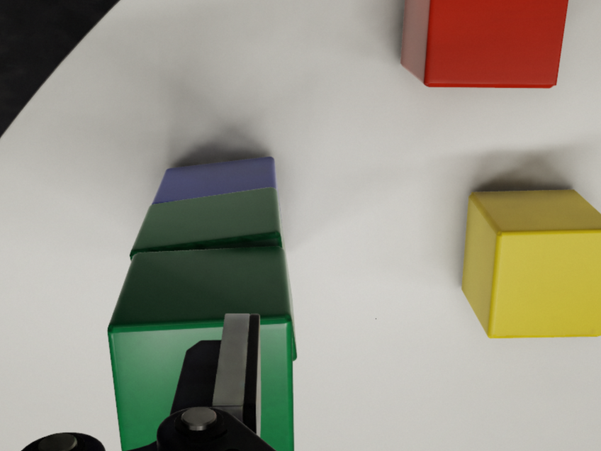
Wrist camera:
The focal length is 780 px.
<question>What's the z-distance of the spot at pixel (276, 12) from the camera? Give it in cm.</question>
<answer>About 32.6 centimeters.</answer>
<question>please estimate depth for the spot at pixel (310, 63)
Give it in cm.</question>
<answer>33.4 centimeters, roughly.</answer>
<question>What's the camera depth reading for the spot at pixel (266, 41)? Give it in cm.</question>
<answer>The spot at pixel (266, 41) sits about 33.0 centimeters away.</answer>
